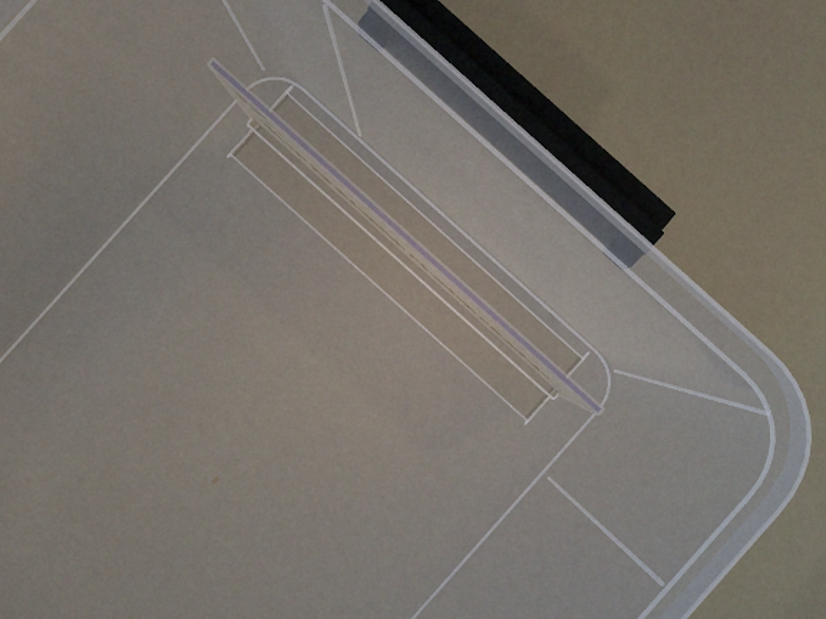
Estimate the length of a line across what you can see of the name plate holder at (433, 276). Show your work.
Actual size ≈ 21.2 cm
Endpoints: (228, 92), (574, 403)
Apparent size = √((574 - 228)² + (403 - 92)²) = 465 px
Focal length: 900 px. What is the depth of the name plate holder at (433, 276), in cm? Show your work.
Depth = focal length · actual size / apparent size = 900 · 21.2 / 465 = 41.0 cm
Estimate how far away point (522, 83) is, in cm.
32.3
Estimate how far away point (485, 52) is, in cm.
32.3
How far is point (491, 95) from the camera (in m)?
0.312
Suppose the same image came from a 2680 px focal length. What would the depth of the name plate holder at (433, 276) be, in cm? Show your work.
Depth = focal length · actual size / apparent size = 2680 · 21.2 / 465 = 122.2 cm
